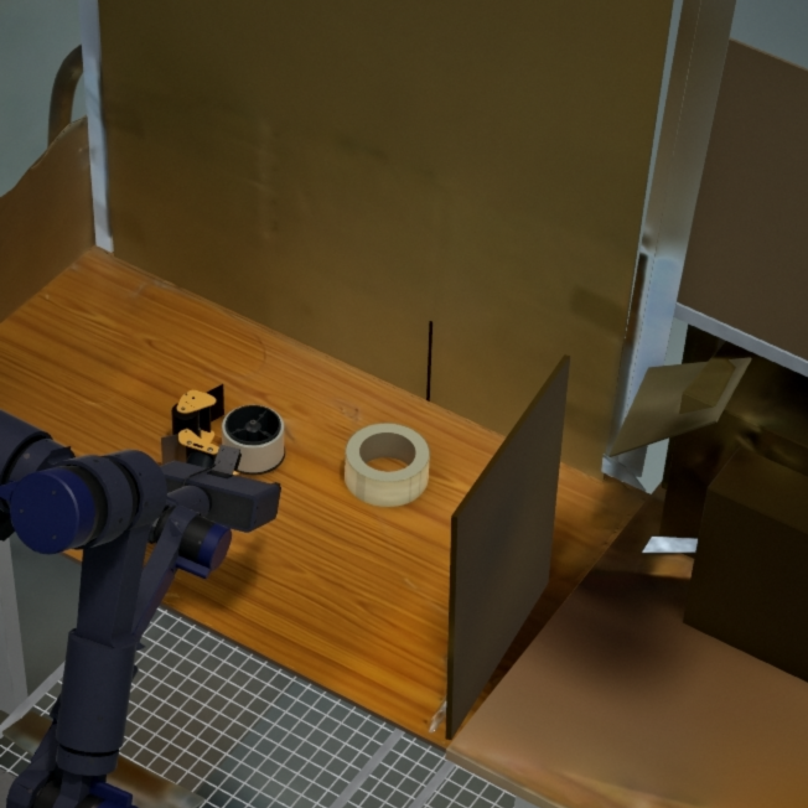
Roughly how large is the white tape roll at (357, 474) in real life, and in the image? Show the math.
Real span ≈ 11.1 cm
Edges: (346, 462), (428, 467)
Span in pixels = √((428 - 346)² + (467 - 462)²) = 82 px
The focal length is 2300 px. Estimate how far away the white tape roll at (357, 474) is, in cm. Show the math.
Depth = focal length × real span / span in pixels = 2300 × 11.1 / 82 = 311.3 cm
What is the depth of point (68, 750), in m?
2.512
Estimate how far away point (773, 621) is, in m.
2.882
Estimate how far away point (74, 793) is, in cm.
248.4
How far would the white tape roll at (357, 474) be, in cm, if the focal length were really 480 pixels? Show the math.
Depth = focal length × real span / span in pixels = 480 × 11.1 / 82 = 65.0 cm
